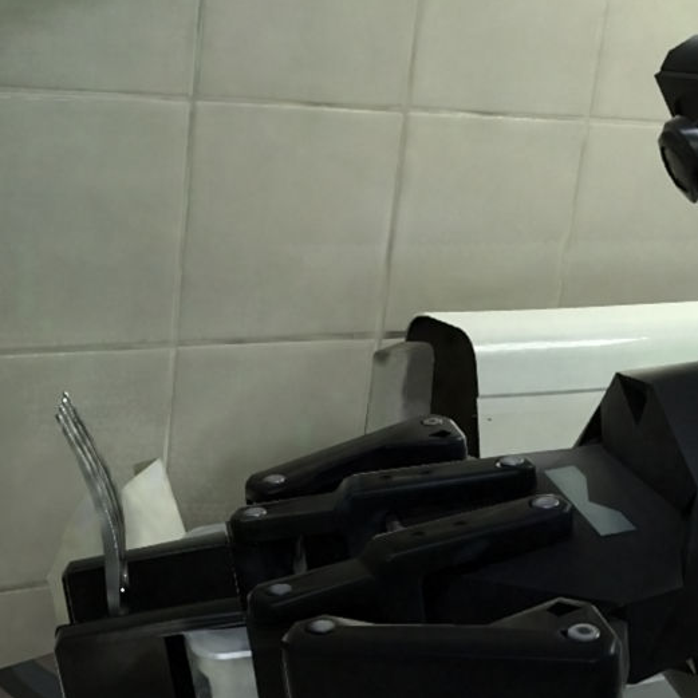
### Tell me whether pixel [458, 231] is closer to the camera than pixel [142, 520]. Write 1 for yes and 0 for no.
0

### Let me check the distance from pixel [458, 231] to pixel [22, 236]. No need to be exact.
Around 22 centimeters

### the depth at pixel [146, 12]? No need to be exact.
Around 55 centimeters

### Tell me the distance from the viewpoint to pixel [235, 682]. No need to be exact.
Around 25 centimeters

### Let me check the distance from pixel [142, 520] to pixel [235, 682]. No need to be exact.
Around 24 centimeters

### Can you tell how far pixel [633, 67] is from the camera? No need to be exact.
Around 69 centimeters

